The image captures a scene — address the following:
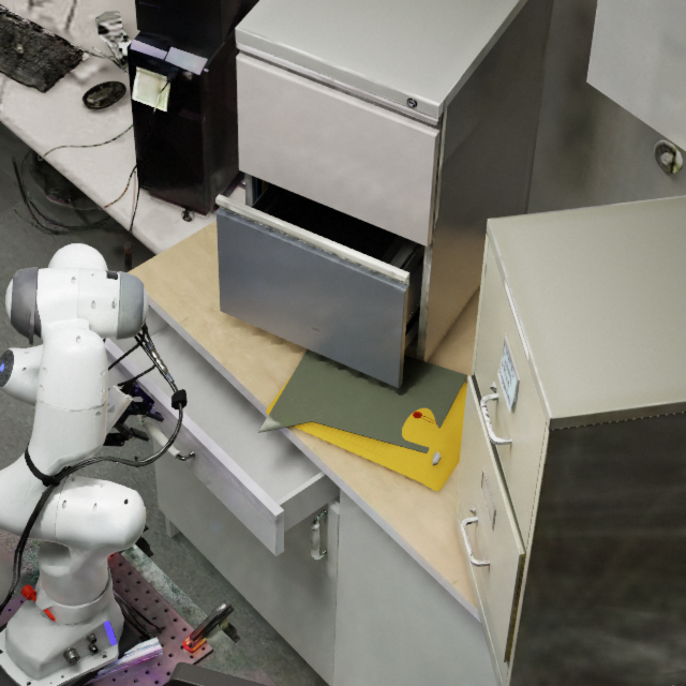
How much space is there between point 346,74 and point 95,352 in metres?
0.64

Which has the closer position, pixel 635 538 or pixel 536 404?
pixel 536 404

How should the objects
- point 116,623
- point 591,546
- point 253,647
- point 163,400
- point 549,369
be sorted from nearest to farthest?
point 549,369 < point 591,546 < point 116,623 < point 163,400 < point 253,647

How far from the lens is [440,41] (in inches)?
135.26

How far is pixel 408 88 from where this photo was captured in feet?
11.02

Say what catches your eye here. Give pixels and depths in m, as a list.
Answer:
- grey-green folder [342,390]: 3.803 m
- file cabinet [358,121]: 3.454 m
- yellow envelope [441,466]: 3.698 m
- dark slab [27,45]: 4.693 m

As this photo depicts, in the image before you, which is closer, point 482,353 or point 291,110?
point 482,353

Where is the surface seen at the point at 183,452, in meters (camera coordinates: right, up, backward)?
(-0.297, -0.205, -3.872)

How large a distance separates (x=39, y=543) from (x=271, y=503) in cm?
42.0

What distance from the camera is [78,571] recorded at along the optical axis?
3.30 meters

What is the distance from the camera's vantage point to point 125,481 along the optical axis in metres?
4.78

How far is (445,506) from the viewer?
365.5 centimetres

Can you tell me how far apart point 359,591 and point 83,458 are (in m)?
0.91

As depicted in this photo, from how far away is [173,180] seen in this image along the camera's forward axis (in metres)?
4.31

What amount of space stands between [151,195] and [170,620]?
1.13 m

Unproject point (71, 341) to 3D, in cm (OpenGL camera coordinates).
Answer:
(-41.1, 0.2, -313.1)

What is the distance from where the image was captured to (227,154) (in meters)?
4.34

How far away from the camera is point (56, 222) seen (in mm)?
5307
